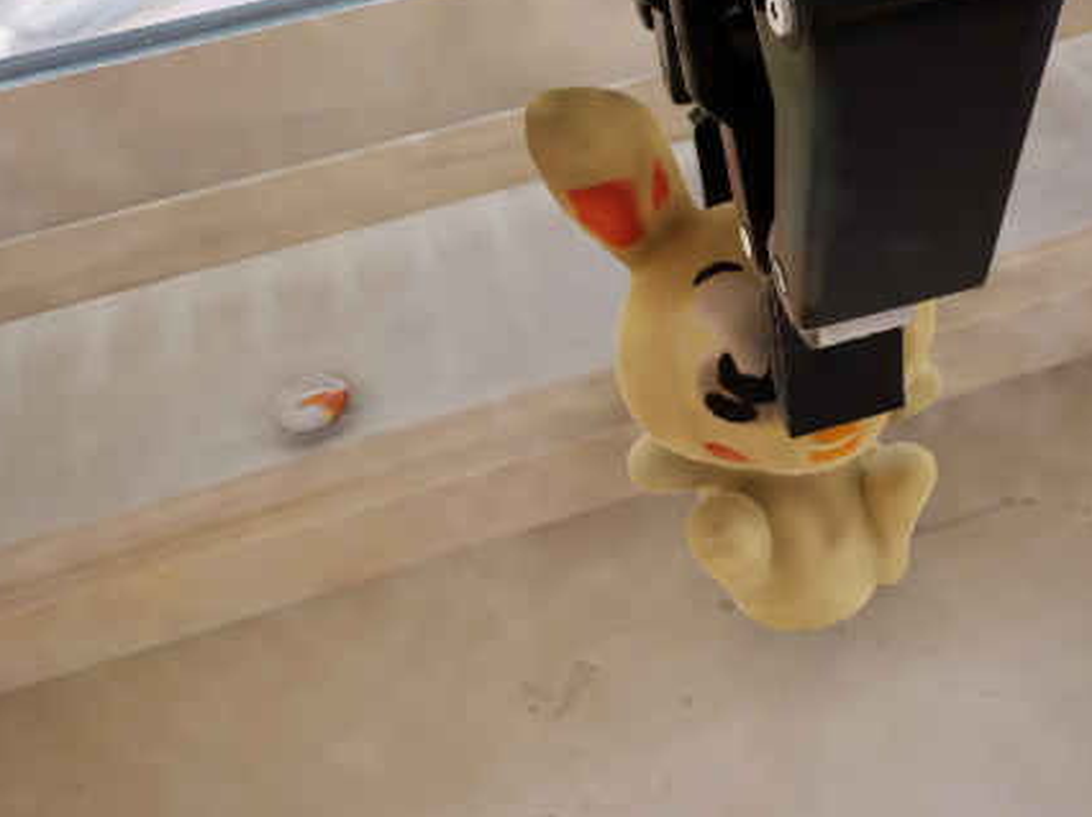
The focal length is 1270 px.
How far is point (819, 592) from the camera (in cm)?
25.4
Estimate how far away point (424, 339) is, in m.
0.295
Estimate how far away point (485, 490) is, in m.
0.329
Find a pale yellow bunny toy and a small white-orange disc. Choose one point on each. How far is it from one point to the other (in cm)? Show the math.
Pale yellow bunny toy: at (767, 516), depth ~ 24.8 cm
Small white-orange disc: at (296, 411), depth ~ 27.2 cm
Offset in the image plane ~ 10.2 cm
Depth offset = 27.2 - 24.8 = 2.4 cm
Total distance = sqrt(offset in the image plane**2 + depth offset**2) = sqrt(10.2**2 + 2.4**2) = 10.5 cm
